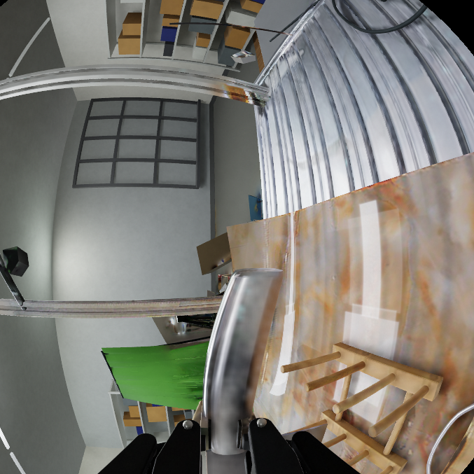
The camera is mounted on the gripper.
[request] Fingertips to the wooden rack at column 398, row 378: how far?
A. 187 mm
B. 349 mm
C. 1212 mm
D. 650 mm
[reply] A
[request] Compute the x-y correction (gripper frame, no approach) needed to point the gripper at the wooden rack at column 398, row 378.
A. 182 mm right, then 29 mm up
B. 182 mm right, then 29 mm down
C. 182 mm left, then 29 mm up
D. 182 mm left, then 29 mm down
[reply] B
